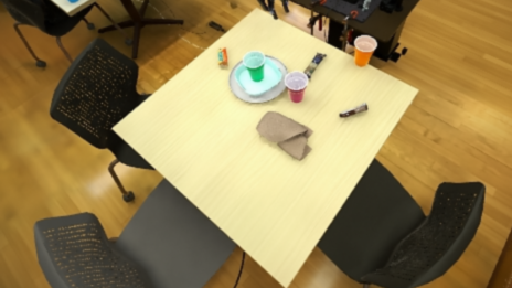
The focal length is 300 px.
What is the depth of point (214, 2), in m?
2.750
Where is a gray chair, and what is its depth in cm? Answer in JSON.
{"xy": [162, 230], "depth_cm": 130.1}
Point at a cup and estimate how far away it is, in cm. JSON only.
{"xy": [296, 82], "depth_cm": 124.3}
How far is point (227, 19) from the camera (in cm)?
261.8
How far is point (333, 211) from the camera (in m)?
1.019
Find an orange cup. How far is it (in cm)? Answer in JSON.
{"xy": [365, 49], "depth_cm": 133.1}
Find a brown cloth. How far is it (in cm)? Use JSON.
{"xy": [277, 130], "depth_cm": 114.9}
